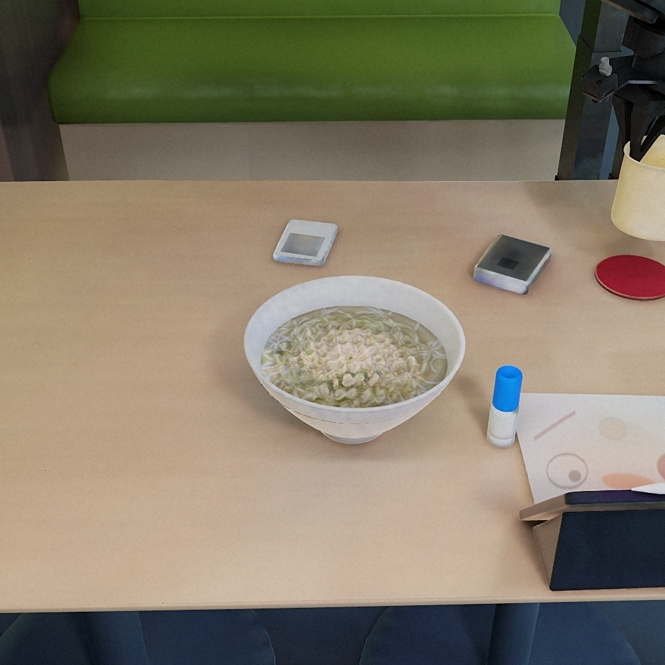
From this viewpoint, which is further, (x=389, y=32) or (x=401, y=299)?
(x=389, y=32)

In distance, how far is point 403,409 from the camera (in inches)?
33.17

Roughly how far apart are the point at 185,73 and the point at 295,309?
1.59m

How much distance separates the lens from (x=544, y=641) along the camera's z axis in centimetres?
159.2

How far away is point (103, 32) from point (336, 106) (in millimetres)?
720

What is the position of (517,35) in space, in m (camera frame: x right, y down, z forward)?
(0.497, -0.799, 2.614)

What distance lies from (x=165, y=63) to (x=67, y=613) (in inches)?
55.47

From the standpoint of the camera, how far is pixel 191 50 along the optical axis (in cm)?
252.8

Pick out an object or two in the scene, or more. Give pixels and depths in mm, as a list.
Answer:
- small dark grey box [506,266]: 1157 mm
- red round coaster [610,275]: 1169 mm
- white bowl [334,373]: 899 mm
- small white bottle [498,437]: 930 mm

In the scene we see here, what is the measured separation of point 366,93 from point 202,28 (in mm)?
567

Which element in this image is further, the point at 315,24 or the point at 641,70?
the point at 315,24

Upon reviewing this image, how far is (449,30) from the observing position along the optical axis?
104.28 inches

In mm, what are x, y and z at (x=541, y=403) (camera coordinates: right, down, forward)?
(212, 72, 984)

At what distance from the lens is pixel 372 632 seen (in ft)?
5.33

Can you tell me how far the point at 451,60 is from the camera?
2.47m

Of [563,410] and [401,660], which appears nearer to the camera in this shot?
[563,410]

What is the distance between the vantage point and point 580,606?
1662mm

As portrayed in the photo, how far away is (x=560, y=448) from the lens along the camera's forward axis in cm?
93.2
